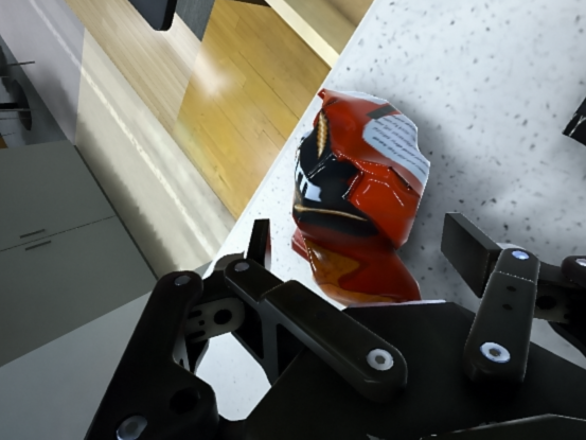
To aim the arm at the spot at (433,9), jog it 41mm right and 102mm up.
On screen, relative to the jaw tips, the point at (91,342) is lower.
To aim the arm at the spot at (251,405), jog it 80mm left and 291mm down.
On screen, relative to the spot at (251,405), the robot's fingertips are higher.
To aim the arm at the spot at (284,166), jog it 36mm left and 2mm up.
